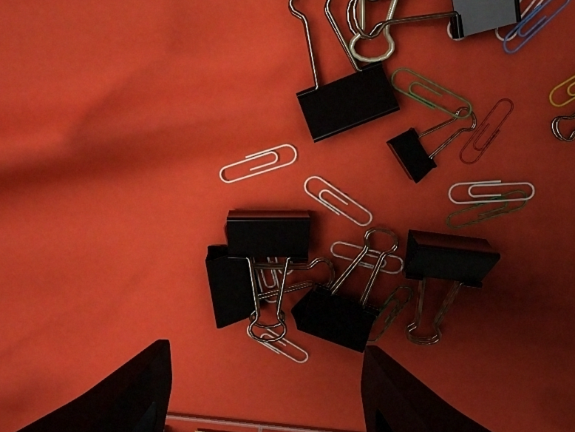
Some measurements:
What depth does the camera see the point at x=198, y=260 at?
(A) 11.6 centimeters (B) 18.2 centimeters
B
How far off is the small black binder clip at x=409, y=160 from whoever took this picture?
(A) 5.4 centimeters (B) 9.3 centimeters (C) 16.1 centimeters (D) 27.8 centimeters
C
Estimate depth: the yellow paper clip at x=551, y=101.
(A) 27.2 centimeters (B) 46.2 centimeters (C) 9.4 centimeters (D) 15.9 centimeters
D
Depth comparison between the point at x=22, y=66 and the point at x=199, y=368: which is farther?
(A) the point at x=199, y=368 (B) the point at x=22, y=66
A
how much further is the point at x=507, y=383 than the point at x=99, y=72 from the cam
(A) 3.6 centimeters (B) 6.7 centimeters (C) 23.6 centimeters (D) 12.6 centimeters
B
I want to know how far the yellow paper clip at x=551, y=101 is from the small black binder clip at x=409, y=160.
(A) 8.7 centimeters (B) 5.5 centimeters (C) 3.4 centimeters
B
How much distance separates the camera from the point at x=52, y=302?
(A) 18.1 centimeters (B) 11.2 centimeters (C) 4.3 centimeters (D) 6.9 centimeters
A
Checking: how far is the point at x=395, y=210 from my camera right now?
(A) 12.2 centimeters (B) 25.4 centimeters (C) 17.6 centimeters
C
